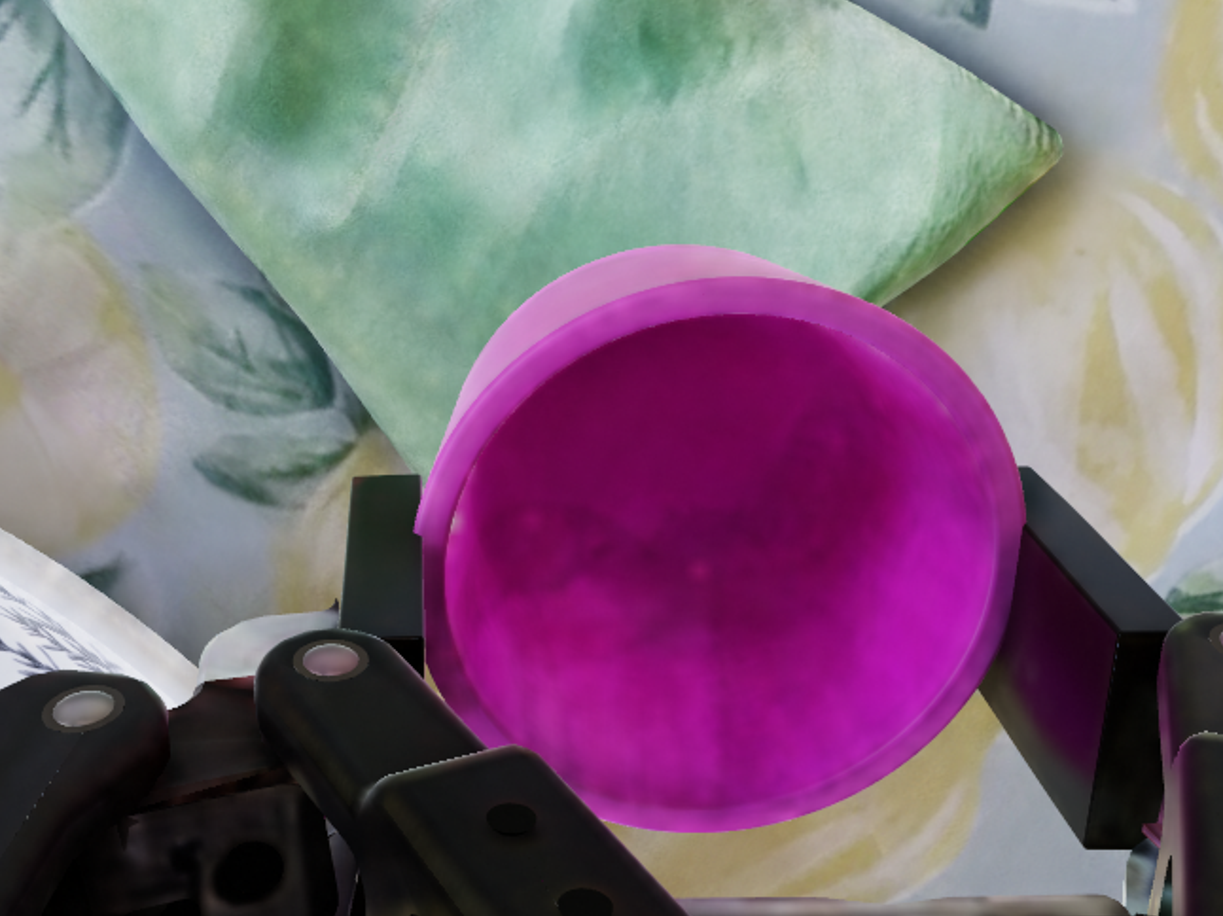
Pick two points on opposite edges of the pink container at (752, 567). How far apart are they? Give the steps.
Physical size ~ 5.9 cm
Edge pixels: (442, 441), (991, 665)
Size in the image = sqrt((991 - 442)**2 + (665 - 441)**2) = 593 px
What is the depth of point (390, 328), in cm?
28.1
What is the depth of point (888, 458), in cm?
17.1
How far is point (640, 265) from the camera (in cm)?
15.7
